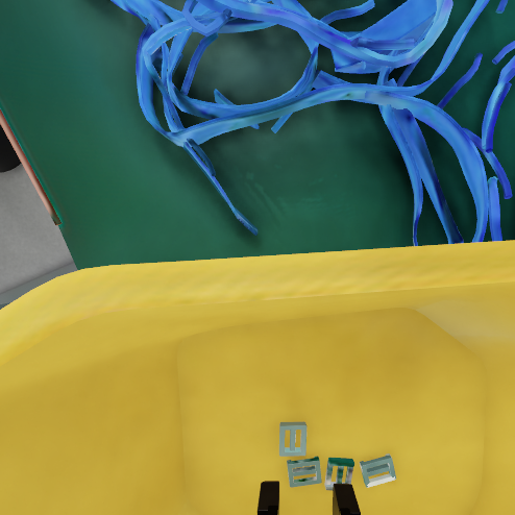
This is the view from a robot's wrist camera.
Should the gripper go up or down in the onboard camera view so it's aimed squarely at pixel (x=384, y=162)?
Answer:
up
Is pixel (x=384, y=162) leftward or rightward of the gripper?
Answer:
right
Say whether the plastic clip near (x=296, y=451) is less than 10 cm from the pincer tips.
Answer:
yes
